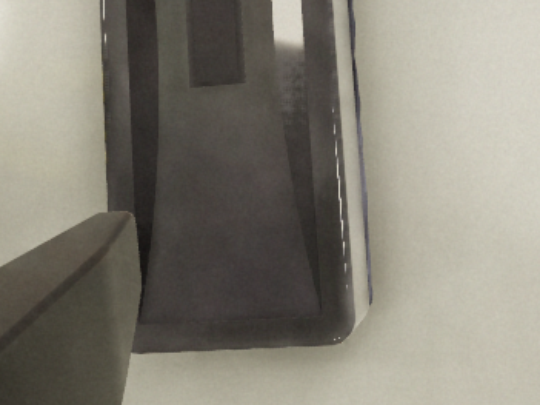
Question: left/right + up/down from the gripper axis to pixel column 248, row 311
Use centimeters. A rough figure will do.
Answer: left by 2 centimeters, down by 5 centimeters

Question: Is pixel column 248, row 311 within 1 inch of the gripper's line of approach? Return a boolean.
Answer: false

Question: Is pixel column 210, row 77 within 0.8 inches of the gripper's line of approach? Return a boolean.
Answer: false

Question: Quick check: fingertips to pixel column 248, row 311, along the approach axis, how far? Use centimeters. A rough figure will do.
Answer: approximately 6 centimeters

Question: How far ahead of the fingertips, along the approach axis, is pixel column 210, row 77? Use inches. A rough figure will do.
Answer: approximately 3 inches

